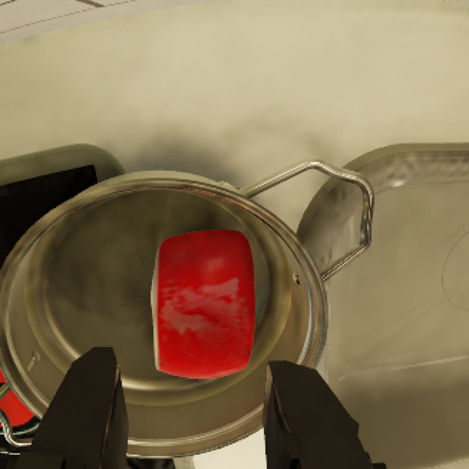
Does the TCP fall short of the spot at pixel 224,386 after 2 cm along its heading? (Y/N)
Y

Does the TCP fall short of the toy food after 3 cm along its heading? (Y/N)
N

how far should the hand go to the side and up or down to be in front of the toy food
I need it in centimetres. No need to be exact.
0 cm to the left, 3 cm up

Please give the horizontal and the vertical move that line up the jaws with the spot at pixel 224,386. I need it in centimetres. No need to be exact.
1 cm to the right, 4 cm down

